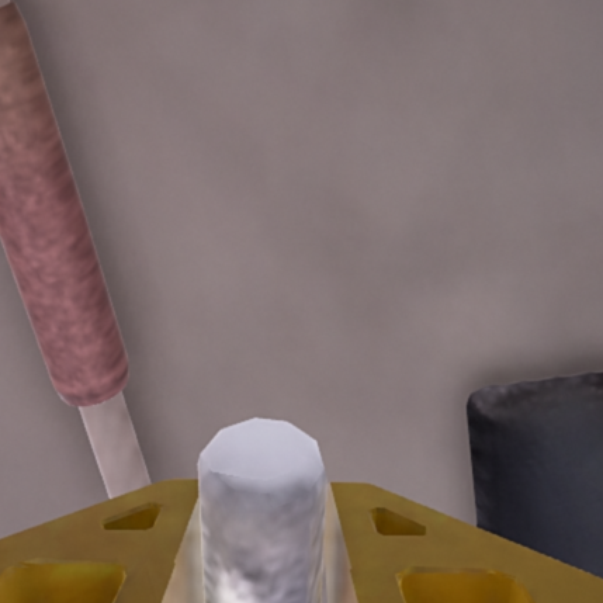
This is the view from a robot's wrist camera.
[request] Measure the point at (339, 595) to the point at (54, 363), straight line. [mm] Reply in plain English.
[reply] The direct distance between the point at (339, 595) and the point at (54, 363) works out to 100mm.
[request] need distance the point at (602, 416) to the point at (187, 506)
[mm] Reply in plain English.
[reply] Straight-line distance, the point at (602, 416) to the point at (187, 506): 128mm.
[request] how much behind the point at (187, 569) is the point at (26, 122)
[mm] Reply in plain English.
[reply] The difference in camera distance, the point at (26, 122) minus the point at (187, 569), is 54mm.
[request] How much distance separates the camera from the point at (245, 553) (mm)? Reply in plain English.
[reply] The z-distance from the camera to the point at (245, 553) is 82mm.
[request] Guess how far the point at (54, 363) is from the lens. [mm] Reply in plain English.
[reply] The depth of the point at (54, 363) is 167mm.
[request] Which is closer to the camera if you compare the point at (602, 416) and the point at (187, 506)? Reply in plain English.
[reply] For the point at (602, 416) versus the point at (187, 506), closer to the camera is the point at (187, 506).
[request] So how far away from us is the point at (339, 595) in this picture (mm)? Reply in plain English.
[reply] The camera's distance to the point at (339, 595) comes out to 85mm.
